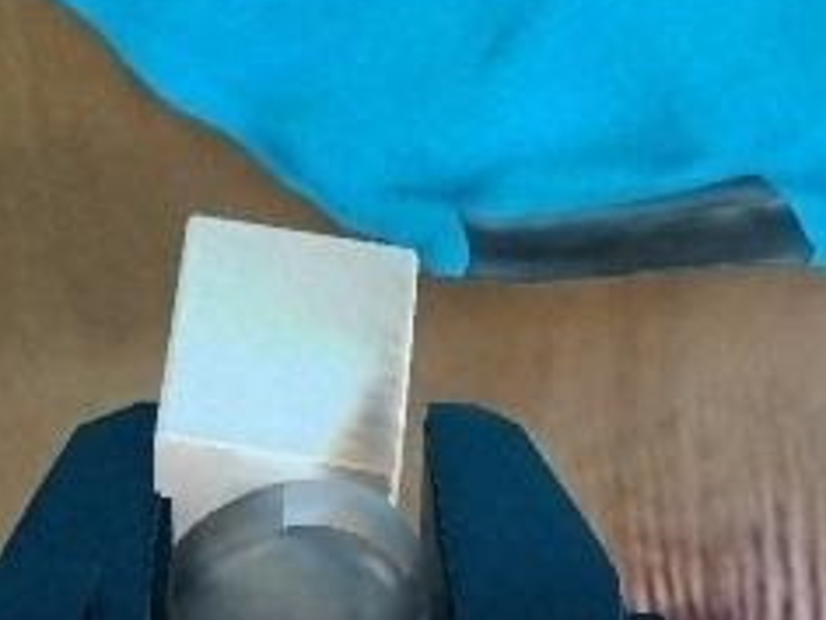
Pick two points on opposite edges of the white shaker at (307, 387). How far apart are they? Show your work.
True span ≈ 2.7 cm
Opposite edges: (164, 376), (405, 396)
Span in the image = √((405 − 164)² + (396 − 376)²) = 242 px
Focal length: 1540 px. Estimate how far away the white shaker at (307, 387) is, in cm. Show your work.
Depth = focal length × true span / span in the image = 1540 × 2.7 / 242 = 17.2 cm
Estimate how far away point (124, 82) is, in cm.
23.0
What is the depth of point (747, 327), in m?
0.249
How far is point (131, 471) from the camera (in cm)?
16.4
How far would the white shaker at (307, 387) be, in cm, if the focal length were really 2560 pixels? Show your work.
Depth = focal length × true span / span in the image = 2560 × 2.7 / 242 = 28.6 cm
